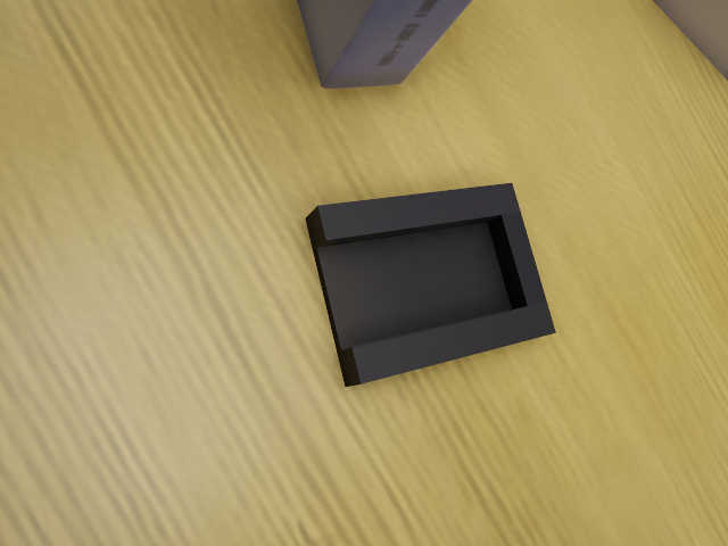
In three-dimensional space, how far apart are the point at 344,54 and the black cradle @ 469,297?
9.3cm.
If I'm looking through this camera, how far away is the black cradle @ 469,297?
21.7cm.
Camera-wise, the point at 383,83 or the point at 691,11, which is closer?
The point at 383,83.
